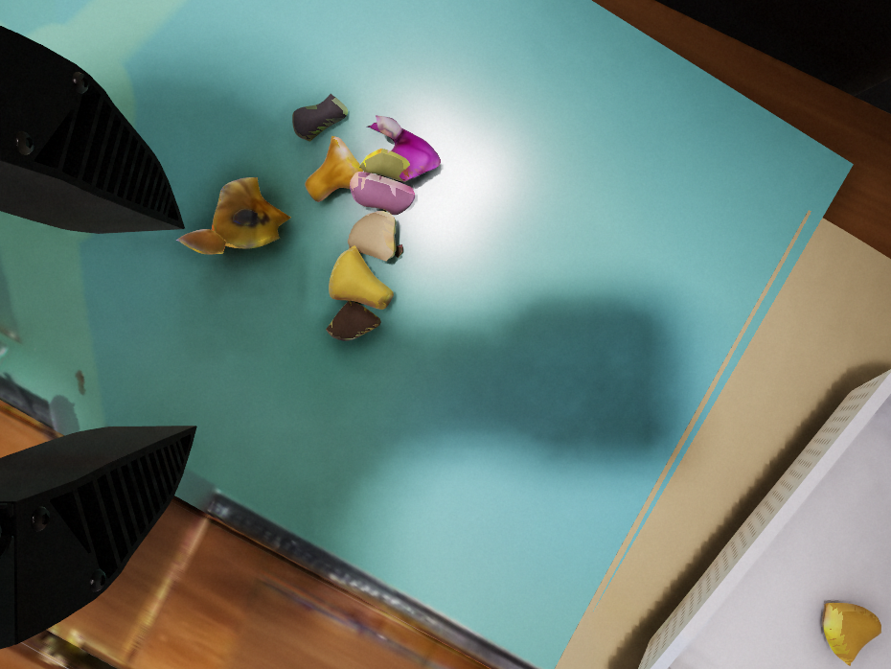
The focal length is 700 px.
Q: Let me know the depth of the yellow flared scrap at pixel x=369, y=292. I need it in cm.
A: 22.5
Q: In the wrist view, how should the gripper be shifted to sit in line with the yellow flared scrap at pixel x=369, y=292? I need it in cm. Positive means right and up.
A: 4.5, 1.1
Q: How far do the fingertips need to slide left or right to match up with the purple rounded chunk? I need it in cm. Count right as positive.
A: 4.9
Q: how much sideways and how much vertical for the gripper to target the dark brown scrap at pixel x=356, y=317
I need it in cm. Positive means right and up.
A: 3.9, 0.3
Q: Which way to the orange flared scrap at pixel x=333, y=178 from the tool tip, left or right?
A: right
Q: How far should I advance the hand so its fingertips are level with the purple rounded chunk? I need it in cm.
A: 5.4
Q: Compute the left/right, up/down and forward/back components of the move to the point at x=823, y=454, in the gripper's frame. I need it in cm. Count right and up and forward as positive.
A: 17.3, -3.4, 3.3
